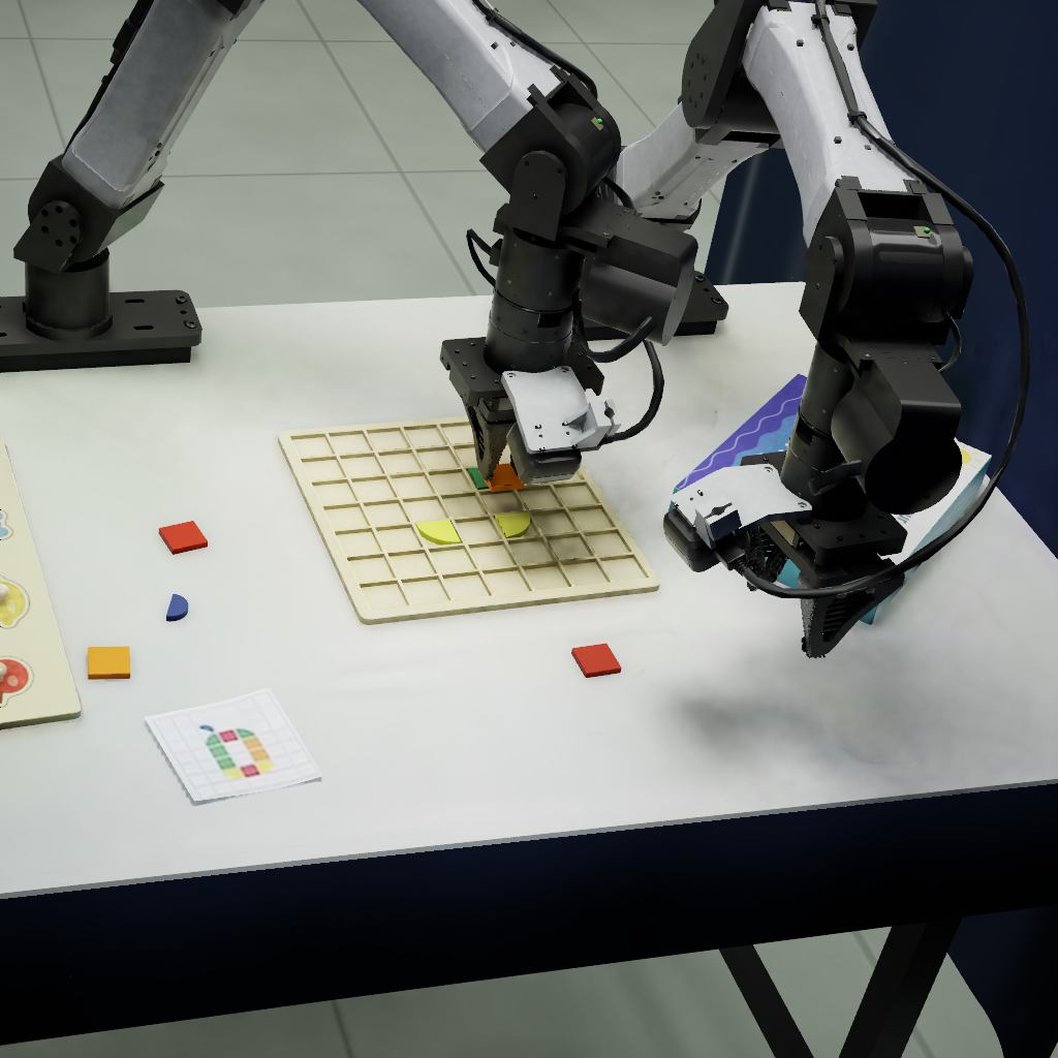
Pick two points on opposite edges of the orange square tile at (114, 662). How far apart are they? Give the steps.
Actual size ≈ 2.6 cm
Edge pixels: (87, 663), (129, 662)
Size in pixels = √((129 - 87)² + (663 - 662)²) = 42 px
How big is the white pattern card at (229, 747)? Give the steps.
Actual size ≈ 8.0 cm
Edge pixels: (170, 762), (296, 732)
Size in pixels = √((296 - 170)² + (762 - 732)²) = 130 px
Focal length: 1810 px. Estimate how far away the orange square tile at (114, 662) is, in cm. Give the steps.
Depth = focal length × actual size / size in pixels = 1810 × 2.6 / 42 = 112.0 cm
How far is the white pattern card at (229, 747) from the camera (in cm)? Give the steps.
Depth = focal length × actual size / size in pixels = 1810 × 8.0 / 130 = 111.4 cm
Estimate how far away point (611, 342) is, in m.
1.550
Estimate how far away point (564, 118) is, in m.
1.152
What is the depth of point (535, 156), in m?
1.136
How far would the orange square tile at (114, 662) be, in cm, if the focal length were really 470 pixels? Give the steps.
Depth = focal length × actual size / size in pixels = 470 × 2.6 / 42 = 29.1 cm
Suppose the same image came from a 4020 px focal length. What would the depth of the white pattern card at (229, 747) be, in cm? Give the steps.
Depth = focal length × actual size / size in pixels = 4020 × 8.0 / 130 = 247.4 cm
